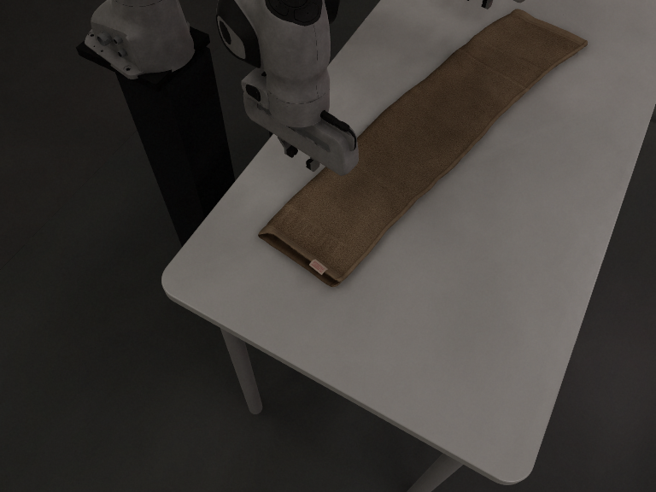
[INFO] more distant: the surface at 311,261 or the brown fabric @ 401,135: the brown fabric @ 401,135
[INFO] distant one of the surface at 93,271, the surface at 376,453: the surface at 93,271
[INFO] range delta the surface at 9,438 minus the surface at 96,58: 0.43m
[INFO] the surface at 25,289 depth (from camera): 1.80m
[INFO] range the brown fabric @ 401,135 to the surface at 319,411: 0.87m
